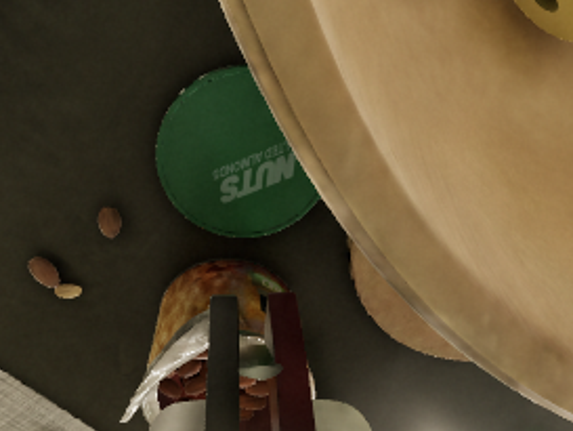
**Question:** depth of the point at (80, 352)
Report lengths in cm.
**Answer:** 25.6 cm.

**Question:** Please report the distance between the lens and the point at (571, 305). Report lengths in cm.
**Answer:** 10.7 cm.

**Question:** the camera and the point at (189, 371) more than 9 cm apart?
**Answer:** Yes.

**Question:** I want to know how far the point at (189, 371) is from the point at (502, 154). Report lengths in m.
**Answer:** 0.164 m.

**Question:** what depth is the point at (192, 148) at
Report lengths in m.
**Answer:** 0.202 m.

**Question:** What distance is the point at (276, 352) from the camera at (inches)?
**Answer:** 3.8 in.

